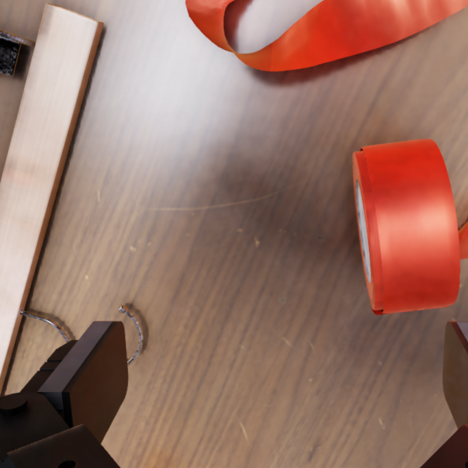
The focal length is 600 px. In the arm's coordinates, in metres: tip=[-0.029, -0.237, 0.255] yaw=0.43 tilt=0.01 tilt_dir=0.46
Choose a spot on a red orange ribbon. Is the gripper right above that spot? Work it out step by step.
Red orange ribbon: at (416, 272)
Spot straight below the gripper: (293, 193)
Error right in the image ≈ 0.056 m
Error up in the image ≈ -0.017 m
Image right, in the arm's axes = (cos(yaw), sin(yaw)) = (cos(0.43), sin(0.43)) = (0.909, 0.417)
Image up, in the arm's axes = (-sin(yaw), cos(yaw)) = (-0.417, 0.909)
Move = error right × image right + error up × image up = 0.056 × (0.909, 0.417) + (-0.017) × (-0.417, 0.909) = (0.058, 0.008) m
Target = tip + move = (-0.029, -0.237) + (0.058, 0.008) = (0.029, -0.229) m
Distance to move = √(0.058² + 0.008²) = 0.059 m
Lined up (within 0.02 m)? 0.059 ≥ 0.02, so no
